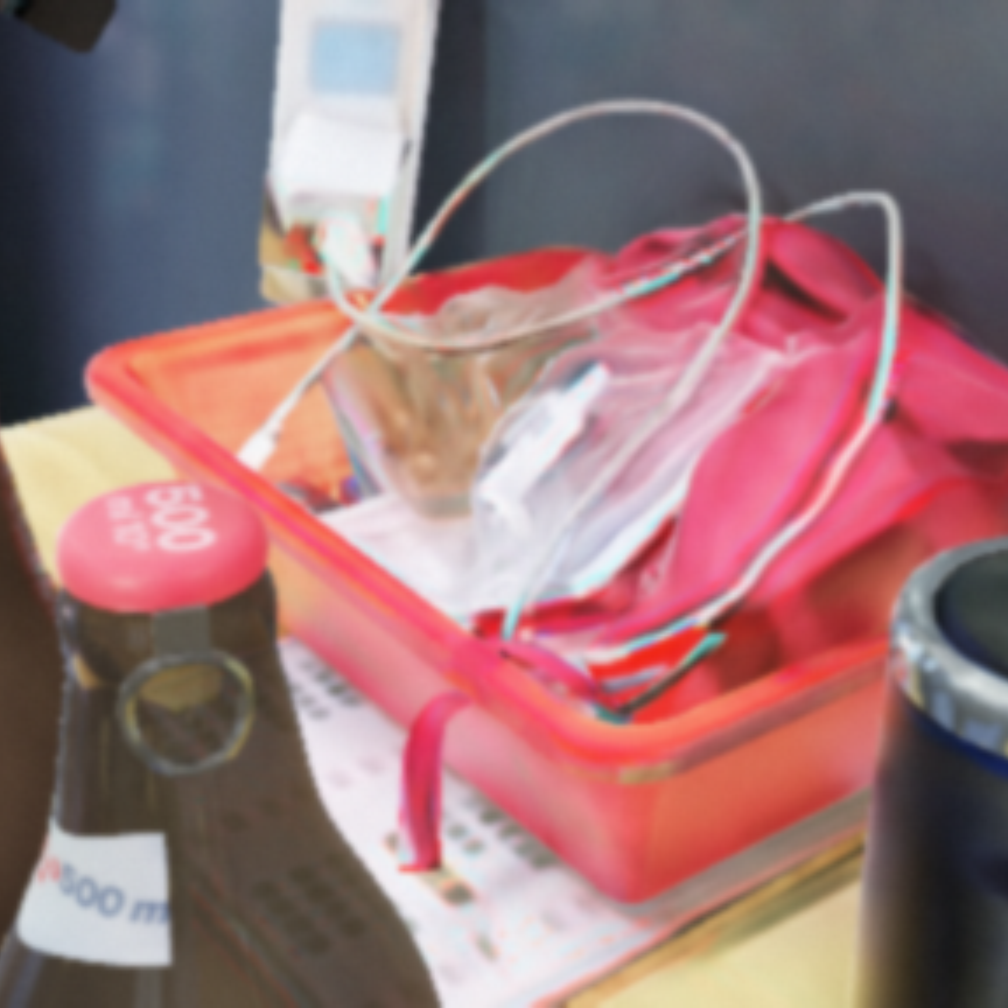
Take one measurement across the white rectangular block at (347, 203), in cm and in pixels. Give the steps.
Real span ≈ 5.0 cm
Opposite edges: (266, 187), (401, 215)
Span in pixels = √((401 - 266)² + (215 - 187)²) = 138 px
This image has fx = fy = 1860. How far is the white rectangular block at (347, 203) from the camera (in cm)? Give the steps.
Distance = focal length × real span / span in pixels = 1860 × 5.0 / 138 = 67.4 cm
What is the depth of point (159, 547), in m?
0.242
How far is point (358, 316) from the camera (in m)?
0.616
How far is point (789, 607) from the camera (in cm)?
47.6
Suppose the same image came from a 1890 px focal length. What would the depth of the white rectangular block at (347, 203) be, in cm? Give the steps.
Distance = focal length × real span / span in pixels = 1890 × 5.0 / 138 = 68.5 cm
